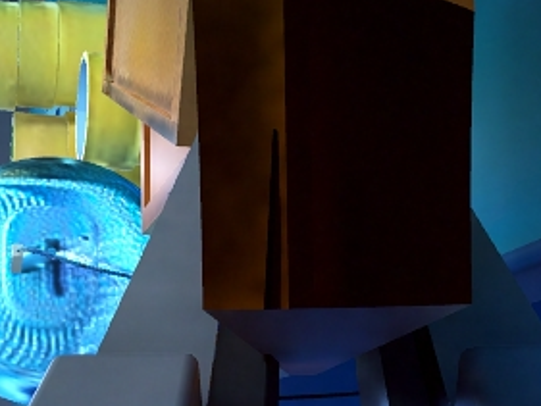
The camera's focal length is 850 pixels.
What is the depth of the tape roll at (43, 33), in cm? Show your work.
Physical size ≈ 8.3 cm
Edges: (35, 107), (39, 0)
Size in the image = √((39 − 35)² + (107 − 0)²) = 107 px
Depth = focal length × physical size ÷ size in the image = 850 × 8.3 ÷ 107 = 65.9 cm
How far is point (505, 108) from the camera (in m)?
0.23
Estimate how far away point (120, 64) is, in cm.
51.3
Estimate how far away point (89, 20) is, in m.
0.67
